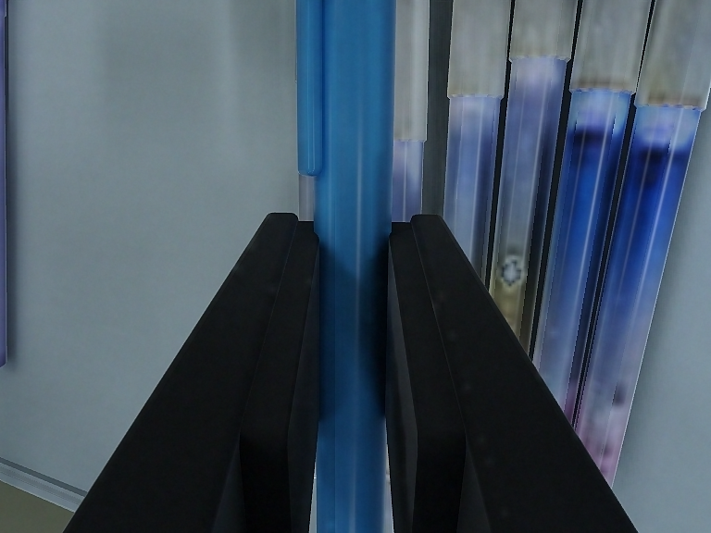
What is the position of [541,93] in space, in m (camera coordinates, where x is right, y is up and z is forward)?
(0.034, 0.032, 0.104)

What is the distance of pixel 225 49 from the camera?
5.66 inches

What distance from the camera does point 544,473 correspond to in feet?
0.10

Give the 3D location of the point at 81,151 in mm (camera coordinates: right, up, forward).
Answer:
(-83, 35, 171)

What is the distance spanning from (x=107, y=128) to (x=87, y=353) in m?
0.07

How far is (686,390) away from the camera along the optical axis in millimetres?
111

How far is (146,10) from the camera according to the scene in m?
0.15

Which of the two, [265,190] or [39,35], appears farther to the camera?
[39,35]

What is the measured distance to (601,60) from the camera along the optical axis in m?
0.10

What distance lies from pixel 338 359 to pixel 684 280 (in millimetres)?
78

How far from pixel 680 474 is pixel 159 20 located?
16.4cm

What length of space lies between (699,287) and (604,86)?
0.140 ft

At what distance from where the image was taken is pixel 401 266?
0.194ft

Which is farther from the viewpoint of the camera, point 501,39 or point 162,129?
point 162,129

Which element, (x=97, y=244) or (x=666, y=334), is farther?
(x=97, y=244)

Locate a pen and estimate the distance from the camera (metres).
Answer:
(588, 172), 0.103 metres

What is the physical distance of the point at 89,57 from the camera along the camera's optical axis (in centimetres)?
16.4

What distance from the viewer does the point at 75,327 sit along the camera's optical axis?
0.18 metres
